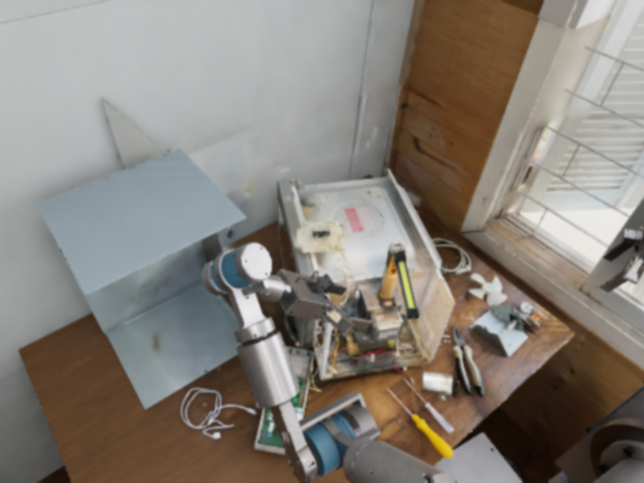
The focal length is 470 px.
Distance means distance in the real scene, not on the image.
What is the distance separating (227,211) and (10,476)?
139.0 cm

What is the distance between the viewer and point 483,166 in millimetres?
1544

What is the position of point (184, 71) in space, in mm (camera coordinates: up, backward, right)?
(399, -1090, -324)

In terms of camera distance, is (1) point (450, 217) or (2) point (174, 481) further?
(1) point (450, 217)

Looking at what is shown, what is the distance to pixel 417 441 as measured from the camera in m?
1.154

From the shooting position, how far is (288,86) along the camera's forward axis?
1328mm

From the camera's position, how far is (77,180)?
1079 mm

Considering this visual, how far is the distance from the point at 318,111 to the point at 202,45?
0.478m

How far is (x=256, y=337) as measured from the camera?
68.9 centimetres

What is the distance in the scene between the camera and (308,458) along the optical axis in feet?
2.247

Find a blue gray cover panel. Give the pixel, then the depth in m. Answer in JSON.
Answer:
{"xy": [141, 279], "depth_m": 1.271}

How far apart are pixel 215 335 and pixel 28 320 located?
498 mm

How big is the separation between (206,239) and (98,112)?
1.538 feet

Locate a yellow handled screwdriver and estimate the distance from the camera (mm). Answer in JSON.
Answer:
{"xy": [442, 448], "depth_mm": 1121}

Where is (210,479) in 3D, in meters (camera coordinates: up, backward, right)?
(-0.544, -1.060, -0.254)

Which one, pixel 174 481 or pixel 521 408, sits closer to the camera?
pixel 174 481

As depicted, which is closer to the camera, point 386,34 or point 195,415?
point 195,415

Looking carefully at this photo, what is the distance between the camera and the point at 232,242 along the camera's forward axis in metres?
1.590

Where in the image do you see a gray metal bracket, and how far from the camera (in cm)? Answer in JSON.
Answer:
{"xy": [500, 330], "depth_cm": 138.7}

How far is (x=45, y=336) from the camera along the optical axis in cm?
127.8

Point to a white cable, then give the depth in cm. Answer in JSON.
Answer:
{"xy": [253, 412], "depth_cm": 116.6}

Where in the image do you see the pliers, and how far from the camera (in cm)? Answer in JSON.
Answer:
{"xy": [458, 341], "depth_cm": 133.9}

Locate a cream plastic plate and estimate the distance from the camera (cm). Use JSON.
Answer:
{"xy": [323, 231], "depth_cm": 112.7}
